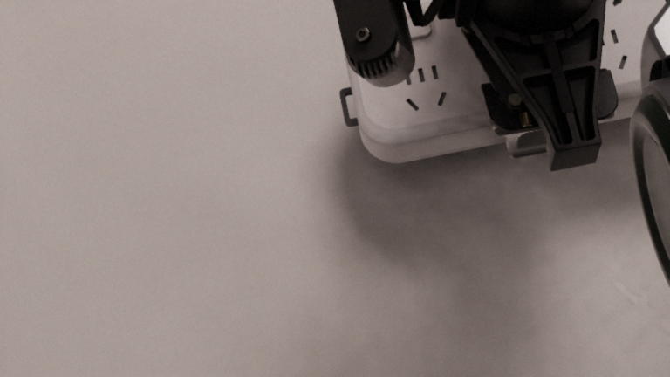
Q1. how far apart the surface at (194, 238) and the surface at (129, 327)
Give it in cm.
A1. 5.4 centimetres

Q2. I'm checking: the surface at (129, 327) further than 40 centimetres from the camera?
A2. Yep

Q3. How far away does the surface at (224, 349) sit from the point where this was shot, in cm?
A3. 82.3 centimetres

